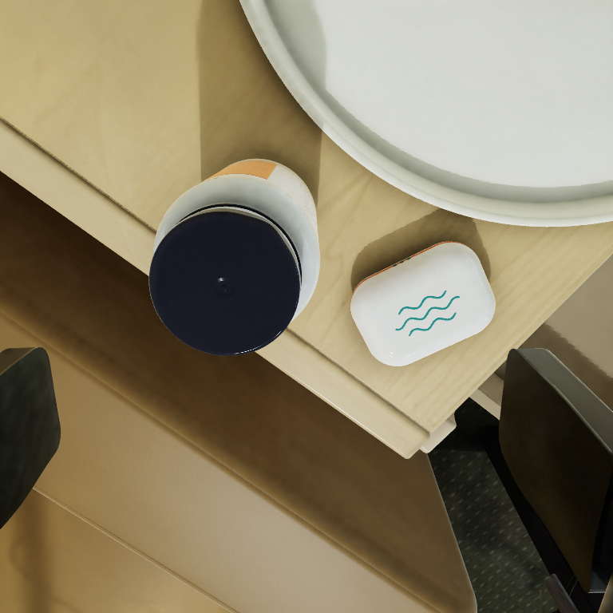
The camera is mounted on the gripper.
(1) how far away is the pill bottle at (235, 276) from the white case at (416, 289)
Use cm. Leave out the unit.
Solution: 10.9
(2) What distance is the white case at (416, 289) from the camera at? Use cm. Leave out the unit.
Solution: 22.5
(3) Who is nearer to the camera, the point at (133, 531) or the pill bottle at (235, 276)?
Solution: pill bottle at (235, 276)
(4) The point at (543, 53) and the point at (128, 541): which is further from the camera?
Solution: point at (128, 541)
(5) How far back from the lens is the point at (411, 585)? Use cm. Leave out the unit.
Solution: 35.0
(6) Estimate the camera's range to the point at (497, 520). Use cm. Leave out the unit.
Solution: 117.9
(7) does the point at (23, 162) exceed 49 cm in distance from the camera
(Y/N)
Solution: N
